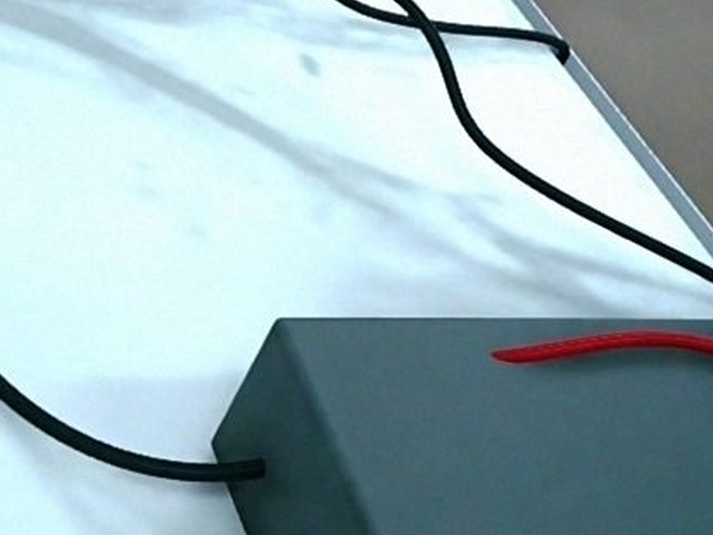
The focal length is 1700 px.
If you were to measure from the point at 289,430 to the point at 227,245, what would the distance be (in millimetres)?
121

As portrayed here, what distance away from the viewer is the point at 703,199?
2.264 feet

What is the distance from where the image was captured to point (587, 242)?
25.17 inches

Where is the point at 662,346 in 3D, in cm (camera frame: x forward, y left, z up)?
(50.8, -9.0, -2.3)

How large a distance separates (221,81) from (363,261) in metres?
0.09

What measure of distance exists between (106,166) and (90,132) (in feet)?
0.06

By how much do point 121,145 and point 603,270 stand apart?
18.5cm

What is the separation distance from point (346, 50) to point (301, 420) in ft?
0.86

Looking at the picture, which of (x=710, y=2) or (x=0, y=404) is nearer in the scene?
(x=0, y=404)

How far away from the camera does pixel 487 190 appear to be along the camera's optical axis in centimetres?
63.8

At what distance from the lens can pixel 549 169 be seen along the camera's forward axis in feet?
2.18

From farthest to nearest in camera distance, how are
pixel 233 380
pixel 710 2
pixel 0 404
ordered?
pixel 710 2
pixel 233 380
pixel 0 404

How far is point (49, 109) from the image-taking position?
567 millimetres

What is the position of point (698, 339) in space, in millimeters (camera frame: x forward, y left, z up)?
(513, -102, -21)

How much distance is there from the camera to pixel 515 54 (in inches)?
28.42

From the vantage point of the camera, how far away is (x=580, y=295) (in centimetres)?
61.2

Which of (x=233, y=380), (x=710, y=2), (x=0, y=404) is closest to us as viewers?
(x=0, y=404)

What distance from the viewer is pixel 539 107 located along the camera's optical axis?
697 mm

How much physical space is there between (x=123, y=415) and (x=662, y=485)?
0.492 ft

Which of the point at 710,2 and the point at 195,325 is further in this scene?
the point at 710,2

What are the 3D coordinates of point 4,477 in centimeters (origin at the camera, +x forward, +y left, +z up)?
(44.7, 9.3, -5.5)

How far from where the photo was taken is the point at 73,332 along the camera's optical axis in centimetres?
49.6
